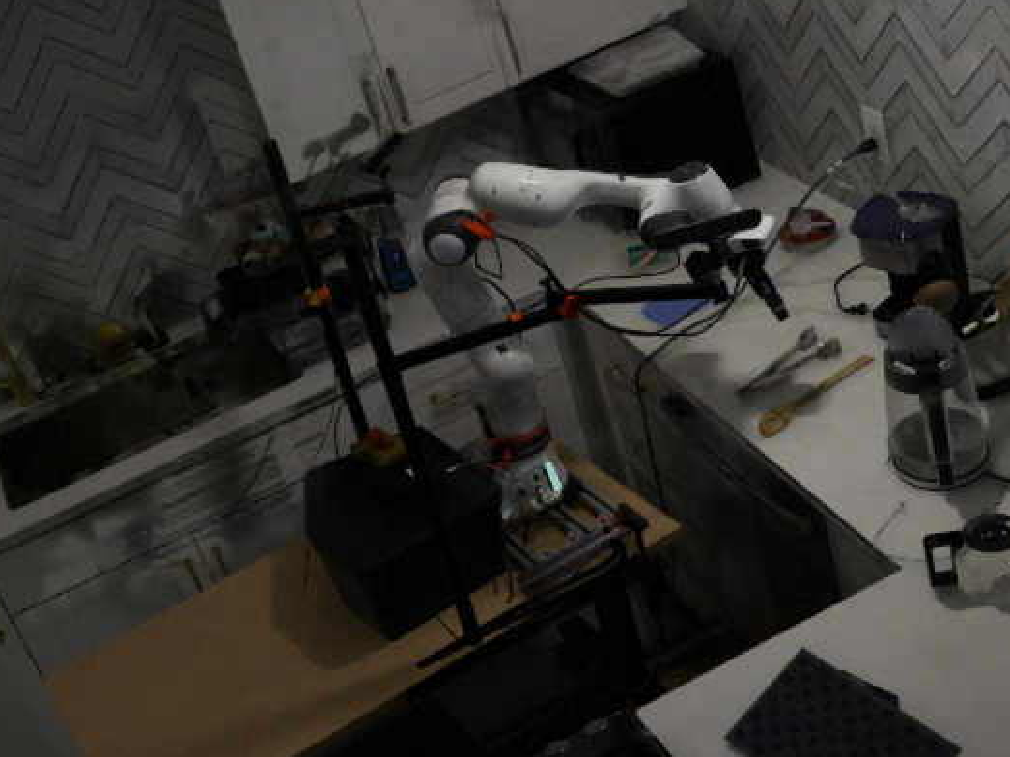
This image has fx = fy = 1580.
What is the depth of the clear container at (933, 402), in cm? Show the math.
Physical size ≈ 31.4 cm
Edge pixels: (916, 307), (945, 484)
Size in pixels = sqrt((945 - 916)^2 + (484 - 307)^2) = 179 px
Depth = focal length * physical size / size in pixels = 1580 * 31.4 / 179 = 277.2 cm
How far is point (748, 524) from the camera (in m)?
3.279
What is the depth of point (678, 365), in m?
3.296
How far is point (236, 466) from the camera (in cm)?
369.7
